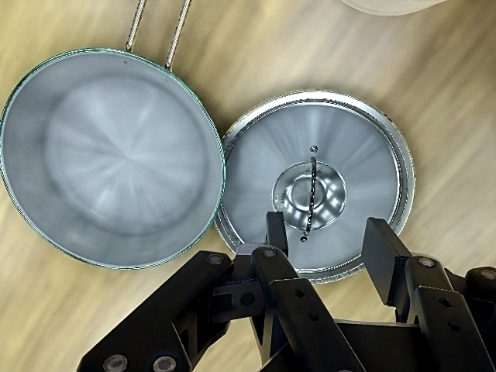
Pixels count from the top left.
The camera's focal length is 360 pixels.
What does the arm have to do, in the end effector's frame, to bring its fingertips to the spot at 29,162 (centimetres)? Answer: 16.1 centimetres to the left, 2.2 centimetres up, 3.8 centimetres forward
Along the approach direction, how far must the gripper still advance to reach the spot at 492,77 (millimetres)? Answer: 54 millimetres
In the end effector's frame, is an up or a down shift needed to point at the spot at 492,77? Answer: Up
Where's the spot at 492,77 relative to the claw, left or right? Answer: Right
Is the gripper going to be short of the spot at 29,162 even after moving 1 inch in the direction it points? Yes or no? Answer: Yes
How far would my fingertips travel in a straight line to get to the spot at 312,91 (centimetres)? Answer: 7.6 centimetres
